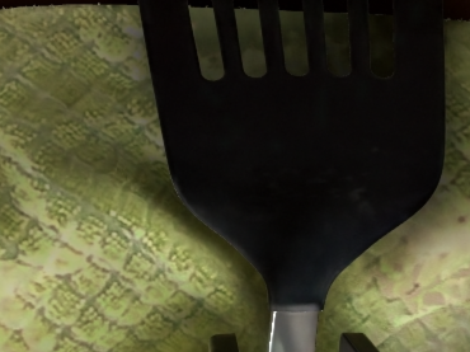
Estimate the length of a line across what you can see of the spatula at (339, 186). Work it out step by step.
Real size ≈ 6.1 cm
Endpoints: (175, 188), (438, 186)
Size in pixels = sqrt((438 - 175)^2 + (188 - 186)^2) = 263 px
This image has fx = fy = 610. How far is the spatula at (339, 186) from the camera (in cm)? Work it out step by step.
Distance from the camera = focal length * real size / size in pixels = 610 * 6.1 / 263 = 14.1 cm
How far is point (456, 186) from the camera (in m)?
0.159
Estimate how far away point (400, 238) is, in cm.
16.5
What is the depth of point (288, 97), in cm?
15.1
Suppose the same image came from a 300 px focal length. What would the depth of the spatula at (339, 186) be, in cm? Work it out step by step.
Distance from the camera = focal length * real size / size in pixels = 300 * 6.1 / 263 = 7.0 cm
